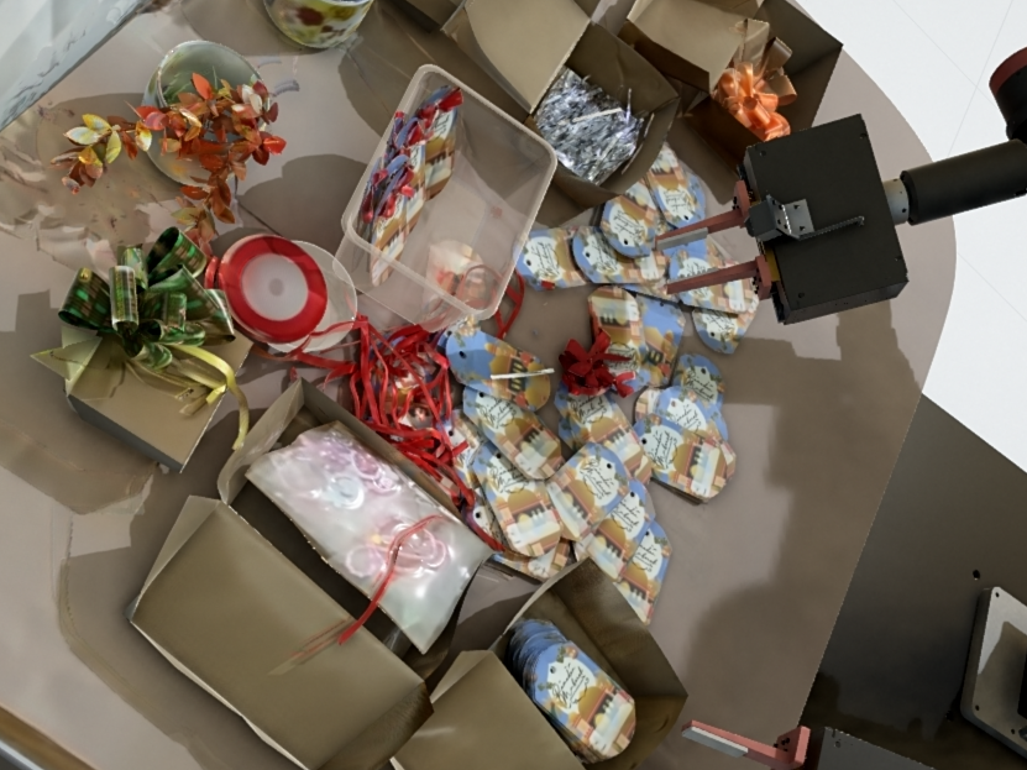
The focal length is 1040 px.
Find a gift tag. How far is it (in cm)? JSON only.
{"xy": [391, 240], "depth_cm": 83.7}
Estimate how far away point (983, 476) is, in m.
1.301
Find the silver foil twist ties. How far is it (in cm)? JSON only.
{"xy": [596, 134], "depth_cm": 98.8}
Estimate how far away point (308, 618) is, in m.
0.730
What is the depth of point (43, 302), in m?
0.746
